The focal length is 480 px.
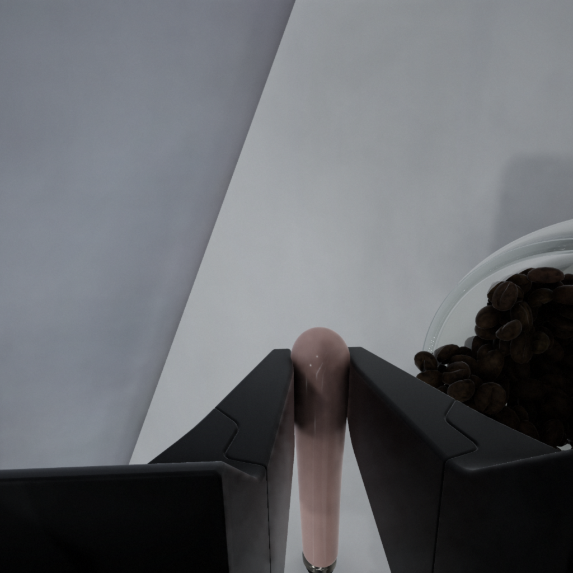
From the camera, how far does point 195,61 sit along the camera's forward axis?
0.925 ft

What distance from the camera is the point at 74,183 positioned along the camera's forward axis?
0.292 meters

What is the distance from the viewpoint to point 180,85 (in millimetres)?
287

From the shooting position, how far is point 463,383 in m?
0.135

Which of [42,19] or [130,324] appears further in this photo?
[130,324]

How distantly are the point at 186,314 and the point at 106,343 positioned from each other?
0.245 feet

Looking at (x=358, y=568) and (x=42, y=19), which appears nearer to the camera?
(x=42, y=19)

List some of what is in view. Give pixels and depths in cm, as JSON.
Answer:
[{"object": "spoon", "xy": [318, 394], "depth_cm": 9.5}]

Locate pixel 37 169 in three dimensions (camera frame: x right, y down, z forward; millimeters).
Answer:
(-142, -67, 273)

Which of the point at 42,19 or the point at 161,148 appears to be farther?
the point at 161,148

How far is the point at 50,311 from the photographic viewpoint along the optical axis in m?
0.355

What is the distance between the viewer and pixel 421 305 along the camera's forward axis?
242mm

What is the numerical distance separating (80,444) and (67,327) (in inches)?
7.97

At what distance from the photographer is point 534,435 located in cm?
13.8

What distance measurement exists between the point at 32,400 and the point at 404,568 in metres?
0.422

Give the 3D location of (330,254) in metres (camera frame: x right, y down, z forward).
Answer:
(0.026, -0.019, 0.283)

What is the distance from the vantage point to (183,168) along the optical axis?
33.3 centimetres

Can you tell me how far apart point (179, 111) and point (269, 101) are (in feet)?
0.186
